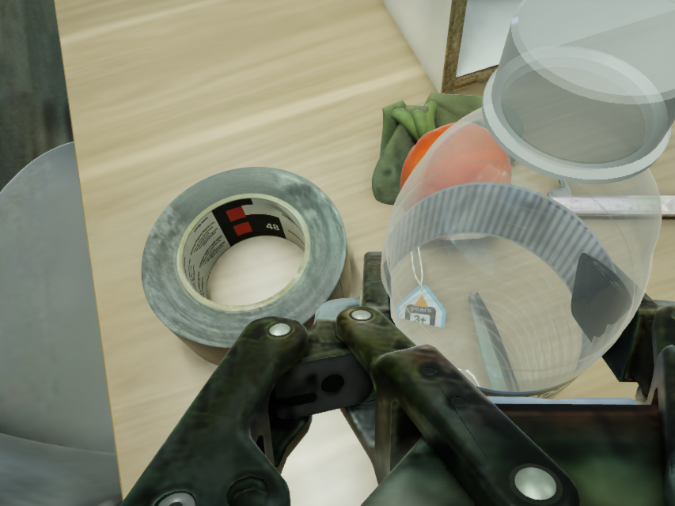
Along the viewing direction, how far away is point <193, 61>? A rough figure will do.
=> 49 cm
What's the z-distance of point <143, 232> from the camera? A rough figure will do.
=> 40 cm
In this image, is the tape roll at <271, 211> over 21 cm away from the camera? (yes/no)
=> yes
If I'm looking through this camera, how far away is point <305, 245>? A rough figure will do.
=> 32 cm
